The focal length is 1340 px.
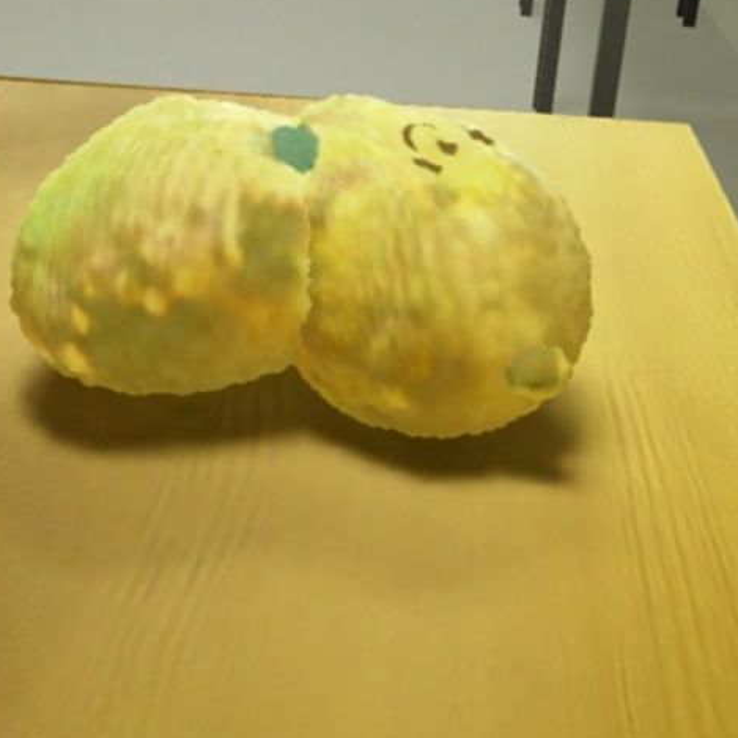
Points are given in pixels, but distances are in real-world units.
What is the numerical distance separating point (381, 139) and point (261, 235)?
2.34 inches

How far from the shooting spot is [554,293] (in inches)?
17.82

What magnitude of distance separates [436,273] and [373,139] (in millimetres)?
64

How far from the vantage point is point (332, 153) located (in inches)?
18.23

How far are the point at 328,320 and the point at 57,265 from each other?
0.09 metres

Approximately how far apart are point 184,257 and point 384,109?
0.336ft

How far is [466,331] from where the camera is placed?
1.428ft

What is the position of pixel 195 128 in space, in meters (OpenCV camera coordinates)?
(-0.059, -0.083, 0.459)

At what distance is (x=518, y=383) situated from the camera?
442 millimetres

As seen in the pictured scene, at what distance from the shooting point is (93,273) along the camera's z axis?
1.426ft

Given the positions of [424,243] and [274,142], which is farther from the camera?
[274,142]

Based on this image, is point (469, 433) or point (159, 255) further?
point (469, 433)

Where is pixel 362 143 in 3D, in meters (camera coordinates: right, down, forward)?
(-0.002, -0.077, 0.462)

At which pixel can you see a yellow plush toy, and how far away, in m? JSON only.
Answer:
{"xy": [446, 299], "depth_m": 0.433}

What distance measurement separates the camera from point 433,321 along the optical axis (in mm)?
432

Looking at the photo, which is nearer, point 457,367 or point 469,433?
point 457,367

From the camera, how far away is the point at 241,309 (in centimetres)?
44.7

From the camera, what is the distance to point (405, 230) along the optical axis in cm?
43.3
